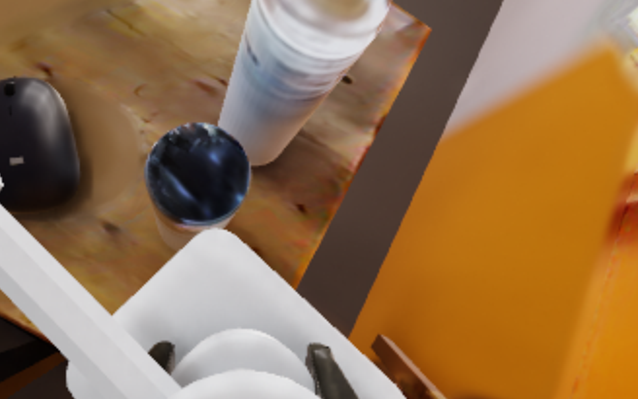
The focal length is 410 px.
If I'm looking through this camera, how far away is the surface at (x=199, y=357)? From the viewpoint of this photo, the surface at (x=199, y=357) is 81 mm away.
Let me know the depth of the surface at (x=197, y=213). Measured from the camera, the surface at (x=197, y=213) is 161 mm away.
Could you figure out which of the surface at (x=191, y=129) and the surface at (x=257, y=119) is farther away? Comparing the surface at (x=191, y=129) with the surface at (x=257, y=119), the object at greater depth is the surface at (x=257, y=119).
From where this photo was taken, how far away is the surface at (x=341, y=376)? The camera's distance to the surface at (x=341, y=376) comes out to 85 mm.
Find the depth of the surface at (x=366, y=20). Relative to the camera, the surface at (x=366, y=20) sits at a depth of 156 mm.
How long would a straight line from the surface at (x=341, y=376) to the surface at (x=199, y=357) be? Between the surface at (x=341, y=376) and the surface at (x=199, y=357), the distance is 29 mm.
